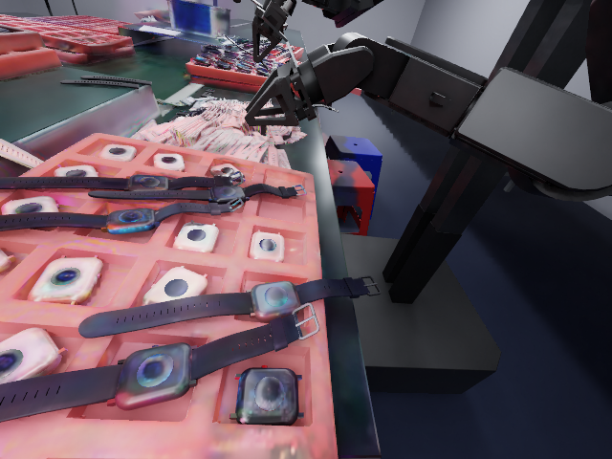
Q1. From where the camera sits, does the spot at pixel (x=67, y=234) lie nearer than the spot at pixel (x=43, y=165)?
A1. yes

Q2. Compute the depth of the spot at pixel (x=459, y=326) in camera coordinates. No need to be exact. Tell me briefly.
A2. 92 cm from the camera.

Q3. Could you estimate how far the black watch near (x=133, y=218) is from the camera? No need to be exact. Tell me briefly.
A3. Approximately 26 cm.

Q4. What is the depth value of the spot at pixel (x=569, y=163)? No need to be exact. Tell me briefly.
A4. Roughly 27 cm.

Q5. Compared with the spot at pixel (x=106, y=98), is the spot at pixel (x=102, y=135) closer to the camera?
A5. yes

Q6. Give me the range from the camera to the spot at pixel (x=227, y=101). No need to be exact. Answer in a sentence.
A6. It's about 75 cm away.

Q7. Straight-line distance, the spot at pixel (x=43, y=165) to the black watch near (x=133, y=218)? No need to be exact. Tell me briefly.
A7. Roughly 15 cm in a straight line.

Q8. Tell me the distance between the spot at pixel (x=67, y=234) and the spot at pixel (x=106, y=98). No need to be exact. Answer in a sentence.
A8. They're about 33 cm apart.

